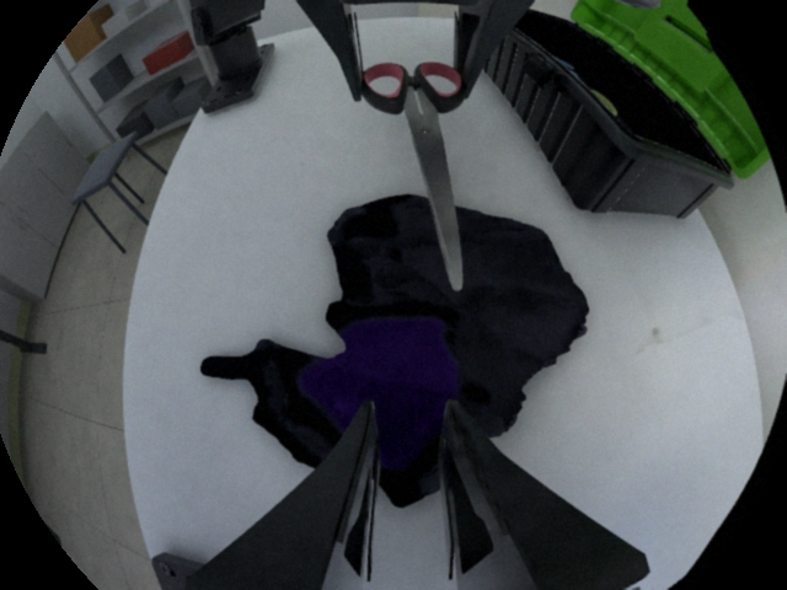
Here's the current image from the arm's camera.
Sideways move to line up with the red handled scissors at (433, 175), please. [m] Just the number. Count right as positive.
0.011
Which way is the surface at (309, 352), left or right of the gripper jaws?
left
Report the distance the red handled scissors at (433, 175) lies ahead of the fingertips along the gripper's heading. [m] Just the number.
0.053
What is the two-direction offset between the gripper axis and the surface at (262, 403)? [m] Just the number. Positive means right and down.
(-0.072, 0.026)
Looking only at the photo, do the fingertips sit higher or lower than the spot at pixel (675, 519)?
higher
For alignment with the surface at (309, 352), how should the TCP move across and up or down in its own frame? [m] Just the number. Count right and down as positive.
(-0.051, 0.012)
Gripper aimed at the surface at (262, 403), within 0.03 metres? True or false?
false
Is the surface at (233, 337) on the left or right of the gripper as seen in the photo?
left
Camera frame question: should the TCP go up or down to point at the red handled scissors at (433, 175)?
up
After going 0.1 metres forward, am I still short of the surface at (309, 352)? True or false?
false
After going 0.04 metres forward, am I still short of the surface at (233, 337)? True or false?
true
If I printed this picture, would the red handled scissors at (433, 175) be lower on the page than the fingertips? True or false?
false
